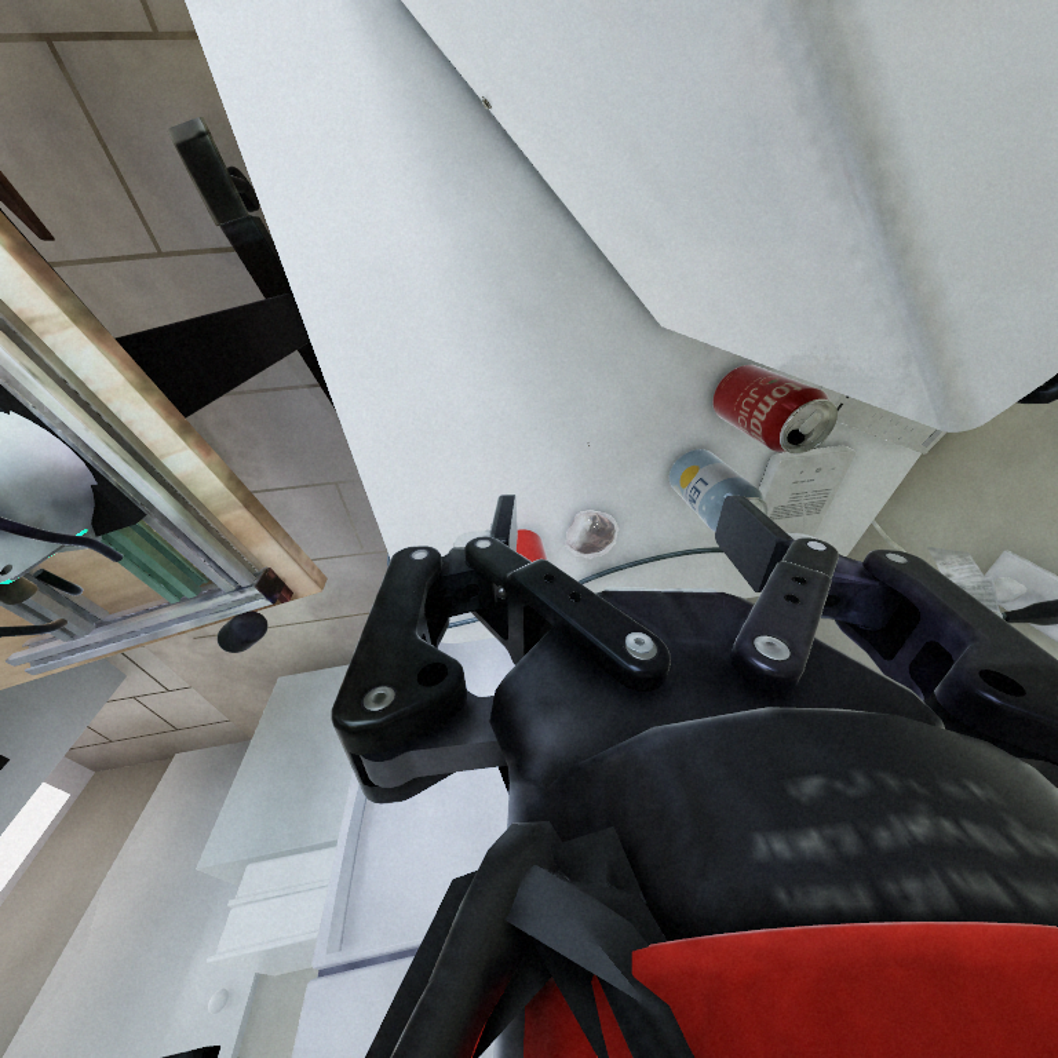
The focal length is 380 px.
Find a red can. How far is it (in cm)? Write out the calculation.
Position in the image: (770, 404)
Edges: (716, 389), (830, 432)
Span in pixels = √((830 − 716)² + (432 − 389)²) = 122 px
Real span ≈ 12.4 cm
Depth = focal length × real span ÷ span in pixels = 380 × 12.4 ÷ 122 = 38.6 cm
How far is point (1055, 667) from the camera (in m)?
0.073
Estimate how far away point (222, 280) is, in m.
0.907
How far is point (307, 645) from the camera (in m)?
1.688
